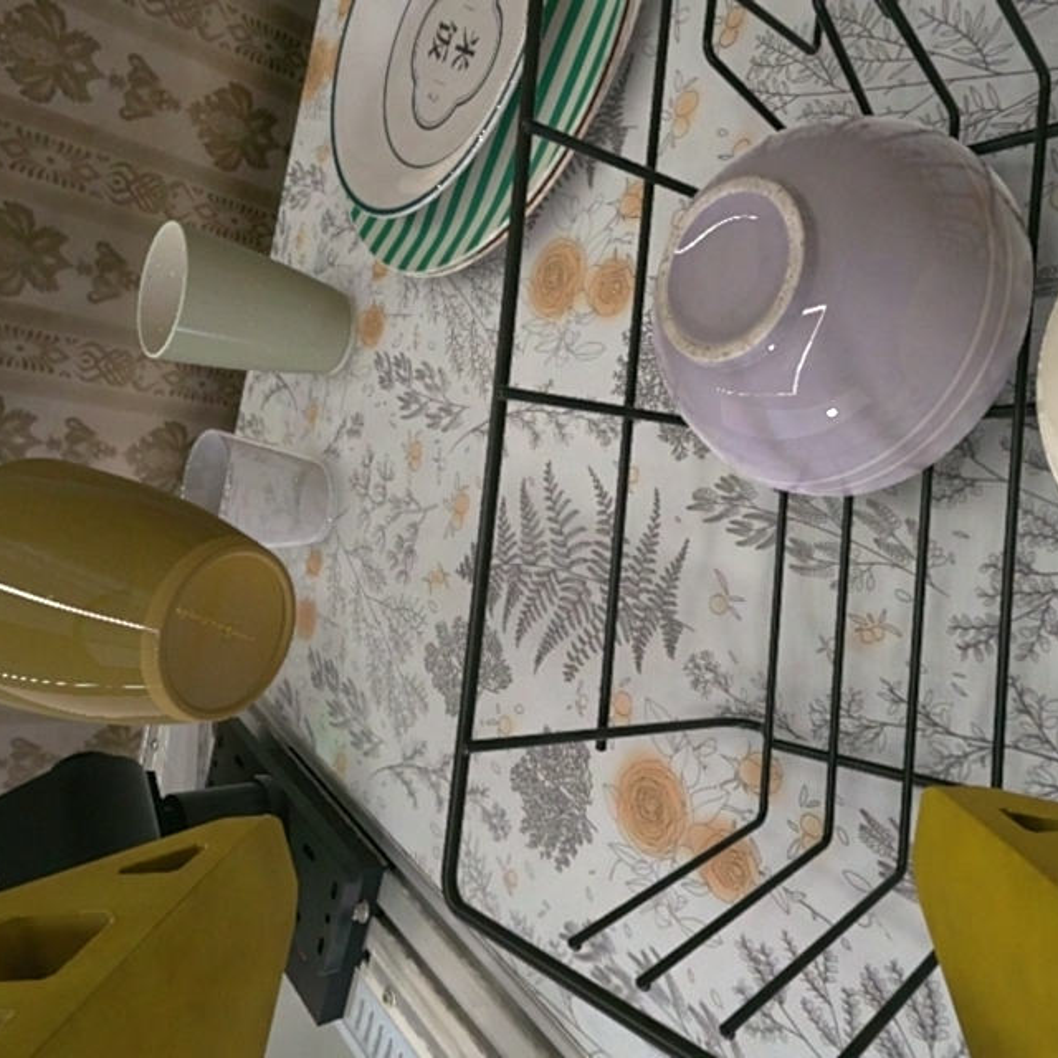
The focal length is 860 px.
Input: Longest visible extent of the tall pale green cup at pixel column 182, row 301? Use cm. Digits only.
Output: 13.3
Input: Teleop here, how wide is the tall pale green cup at pixel column 182, row 301 so I can set the jaws? Use cm. Digits only.
Output: 7.1
Input: Which is nearer to us in this shot, the black wire dish rack at pixel column 470, row 915 or the mustard yellow cup at pixel column 58, row 614?
Output: mustard yellow cup
Input: In this picture, how far from the camera is the light purple bowl at pixel column 834, row 262? Use cm. Digits only.
Output: 22.0
Input: Distance, the light purple bowl at pixel column 834, row 262 to the tall pale green cup at pixel column 182, row 301? Use cm. Digits only.
Output: 39.5
